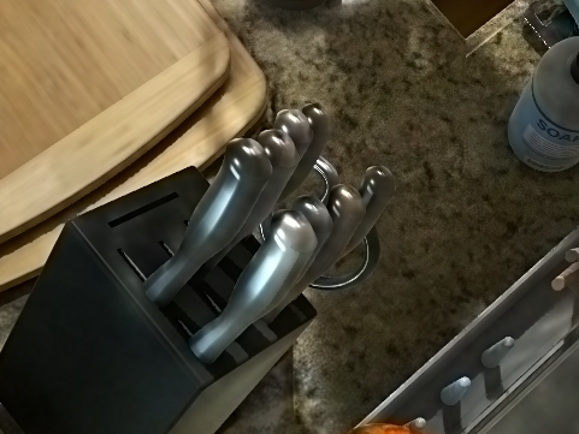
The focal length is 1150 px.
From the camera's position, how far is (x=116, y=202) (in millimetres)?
689

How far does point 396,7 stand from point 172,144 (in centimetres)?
21.9

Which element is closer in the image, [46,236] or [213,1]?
[46,236]

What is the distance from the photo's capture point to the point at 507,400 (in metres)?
0.767

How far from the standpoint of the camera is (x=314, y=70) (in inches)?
36.64

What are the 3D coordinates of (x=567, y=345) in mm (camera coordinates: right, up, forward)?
(191, -88, 778)

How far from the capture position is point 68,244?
67.2 centimetres

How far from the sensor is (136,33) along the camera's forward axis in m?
0.901

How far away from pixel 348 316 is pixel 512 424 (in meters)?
0.148

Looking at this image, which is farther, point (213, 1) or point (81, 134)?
point (213, 1)

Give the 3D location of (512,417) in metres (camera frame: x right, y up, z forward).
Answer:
(0.164, -0.148, 0.834)

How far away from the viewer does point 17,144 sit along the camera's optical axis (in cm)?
87.5

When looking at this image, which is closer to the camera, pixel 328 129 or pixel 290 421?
pixel 328 129

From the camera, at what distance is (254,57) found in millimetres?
933

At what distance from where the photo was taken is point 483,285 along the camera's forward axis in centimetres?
88.2

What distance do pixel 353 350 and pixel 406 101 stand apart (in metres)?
0.207

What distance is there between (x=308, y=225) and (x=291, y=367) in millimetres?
311
